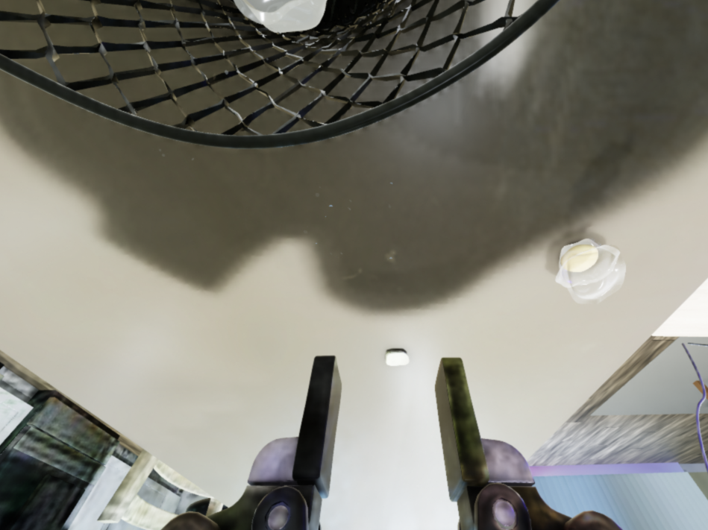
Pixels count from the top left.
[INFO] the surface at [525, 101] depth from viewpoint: 14.9 cm.
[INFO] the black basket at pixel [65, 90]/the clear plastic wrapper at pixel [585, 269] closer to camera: The black basket.
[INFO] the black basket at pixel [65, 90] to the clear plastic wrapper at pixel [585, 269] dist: 23.9 cm.
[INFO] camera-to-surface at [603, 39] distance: 13.1 cm.
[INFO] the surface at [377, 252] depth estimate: 21.3 cm.
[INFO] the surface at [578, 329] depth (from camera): 25.4 cm.
